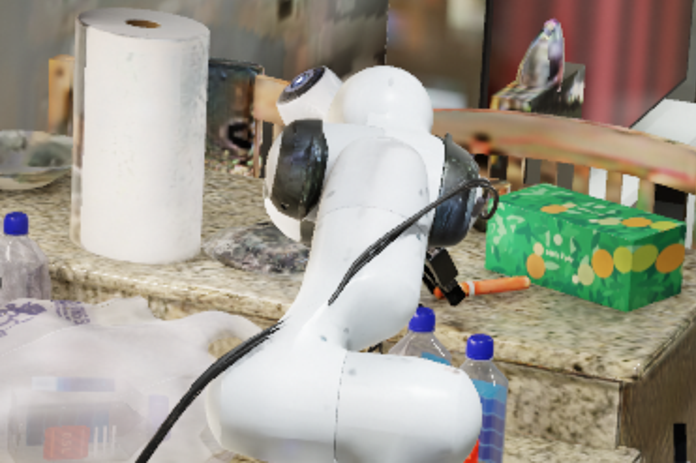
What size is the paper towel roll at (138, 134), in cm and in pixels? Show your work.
Real span ≈ 31.7 cm
Edge pixels: (133, 262), (143, 9)
Span in pixels = sqrt((143 - 133)^2 + (262 - 9)^2) = 253 px
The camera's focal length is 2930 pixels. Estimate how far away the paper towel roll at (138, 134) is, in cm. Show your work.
Distance = focal length * real span / span in pixels = 2930 * 31.7 / 253 = 367.1 cm
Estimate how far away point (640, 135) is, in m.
4.027
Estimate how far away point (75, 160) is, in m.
3.672
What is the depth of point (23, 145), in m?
4.031
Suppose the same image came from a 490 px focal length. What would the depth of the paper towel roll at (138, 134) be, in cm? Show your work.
Distance = focal length * real span / span in pixels = 490 * 31.7 / 253 = 61.4 cm
